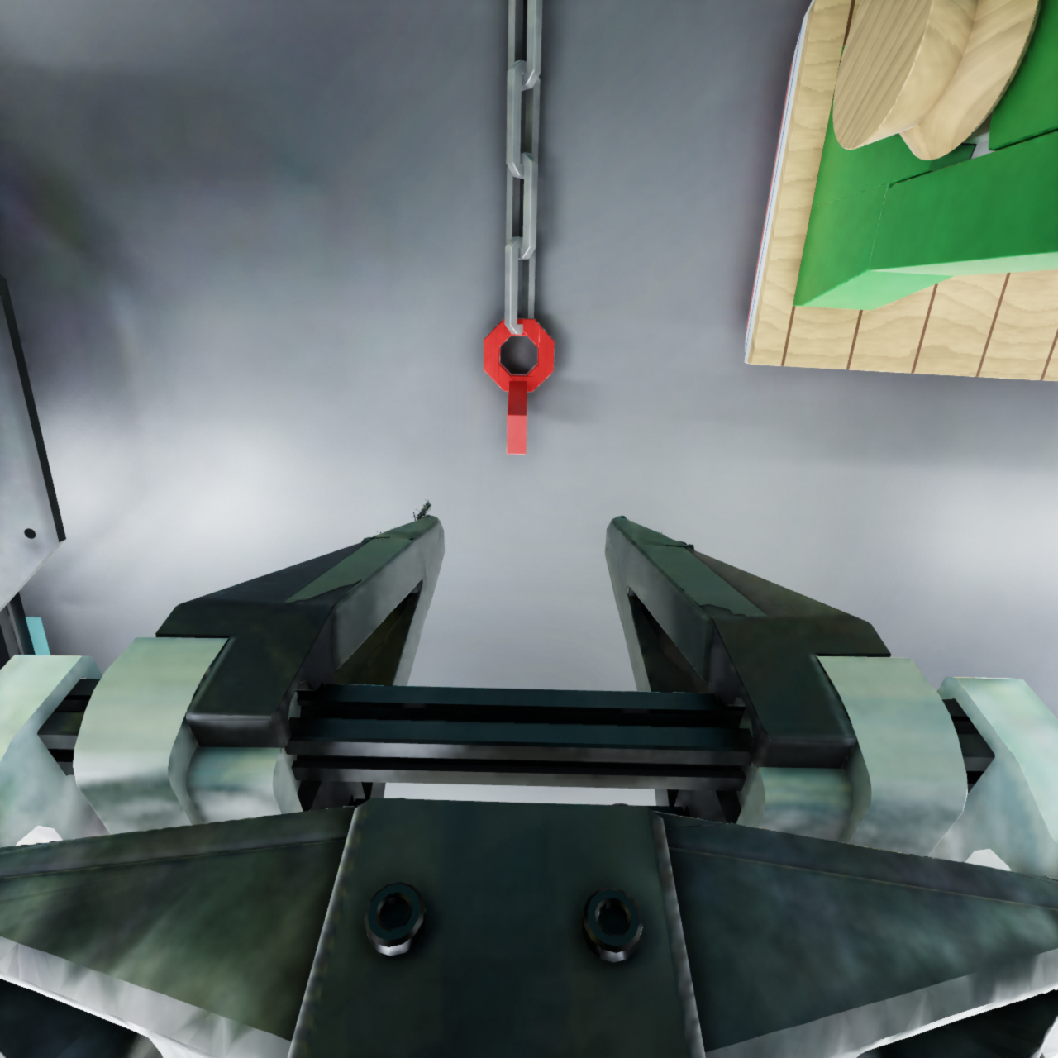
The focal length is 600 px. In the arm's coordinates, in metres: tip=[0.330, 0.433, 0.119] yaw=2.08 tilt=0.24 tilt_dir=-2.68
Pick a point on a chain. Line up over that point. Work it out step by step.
Chain: pixel (523, 78)
Spot straight below the gripper: (525, 453)
Offset right in the image ≈ -0.002 m
Offset up in the image ≈ 0.123 m
Image right, in the arm's axes = (cos(yaw), sin(yaw)) = (cos(2.08), sin(2.08)) = (-0.487, 0.873)
Image up, in the arm's axes = (-sin(yaw), cos(yaw)) = (-0.873, -0.487)
Move = offset right × image right + offset up × image up = -0.002 × (-0.487, 0.873) + 0.123 × (-0.873, -0.487) = (-0.106, -0.062) m
Target = tip + move = (0.330, 0.433) + (-0.106, -0.062) = (0.224, 0.371) m
Distance to move = √((-0.106)² + (-0.062)²) = 0.123 m
Lined up to begin with (within 0.02 m)? 0.123 ≥ 0.02, so no
